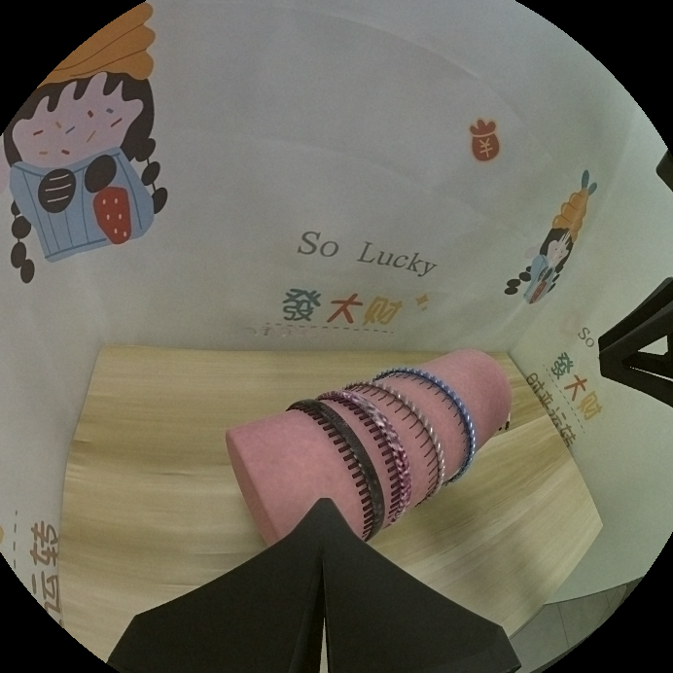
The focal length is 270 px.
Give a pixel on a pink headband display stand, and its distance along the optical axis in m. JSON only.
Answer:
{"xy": [293, 452], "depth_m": 0.137}

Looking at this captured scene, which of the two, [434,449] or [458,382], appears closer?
[434,449]

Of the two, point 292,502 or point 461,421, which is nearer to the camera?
point 292,502

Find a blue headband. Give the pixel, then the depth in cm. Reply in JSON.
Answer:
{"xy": [465, 415], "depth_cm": 19.0}

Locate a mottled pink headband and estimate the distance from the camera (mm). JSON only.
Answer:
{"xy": [365, 404], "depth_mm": 172}

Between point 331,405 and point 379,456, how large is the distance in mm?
50

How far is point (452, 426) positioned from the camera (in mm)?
186

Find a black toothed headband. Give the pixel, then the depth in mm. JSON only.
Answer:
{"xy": [379, 499], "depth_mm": 134}

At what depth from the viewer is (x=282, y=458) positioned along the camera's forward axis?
0.434 ft

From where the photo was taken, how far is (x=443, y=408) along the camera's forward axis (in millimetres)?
191

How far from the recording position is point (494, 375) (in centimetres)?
24.4

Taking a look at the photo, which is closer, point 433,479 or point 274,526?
point 274,526

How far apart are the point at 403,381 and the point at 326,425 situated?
8.4cm

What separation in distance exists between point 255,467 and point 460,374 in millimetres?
192

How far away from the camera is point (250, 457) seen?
0.421ft

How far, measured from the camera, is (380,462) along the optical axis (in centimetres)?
14.8

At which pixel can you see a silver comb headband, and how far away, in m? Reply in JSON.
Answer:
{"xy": [430, 426], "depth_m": 0.171}

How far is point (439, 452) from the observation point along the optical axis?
0.550 feet

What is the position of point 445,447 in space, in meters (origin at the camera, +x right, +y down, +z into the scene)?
(0.082, 0.082, 0.176)

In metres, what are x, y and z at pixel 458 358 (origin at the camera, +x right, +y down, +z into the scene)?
(0.128, 0.022, 0.261)

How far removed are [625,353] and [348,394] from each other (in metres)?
0.182

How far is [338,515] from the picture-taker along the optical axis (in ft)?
0.198
